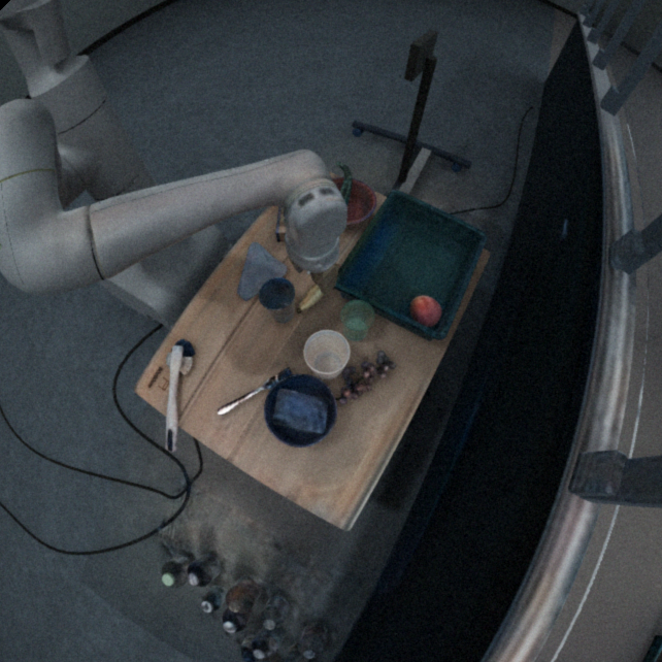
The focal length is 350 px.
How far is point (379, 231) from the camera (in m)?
0.853
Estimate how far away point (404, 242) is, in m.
0.859
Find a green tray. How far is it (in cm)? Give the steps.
Location: (411, 232)
Edges: (359, 237), (466, 291)
Apparent span = sqrt((466 - 359)^2 + (291 - 237)^2) = 120 px
Physical span ≈ 26.9 cm
Distance = focal length * physical span / apparent span = 350 * 26.9 / 120 = 78.5 cm
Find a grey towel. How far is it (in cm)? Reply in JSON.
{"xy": [256, 268], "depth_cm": 80.2}
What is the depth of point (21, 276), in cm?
23.0
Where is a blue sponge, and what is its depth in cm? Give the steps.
Location: (308, 409)
Edges: (275, 406), (326, 416)
Apparent span = sqrt((326 - 275)^2 + (416 - 406)^2) = 52 px
Physical span ≈ 10.2 cm
Distance = focal length * physical span / apparent span = 350 * 10.2 / 52 = 68.7 cm
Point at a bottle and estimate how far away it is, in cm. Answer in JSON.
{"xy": [204, 575], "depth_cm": 87.3}
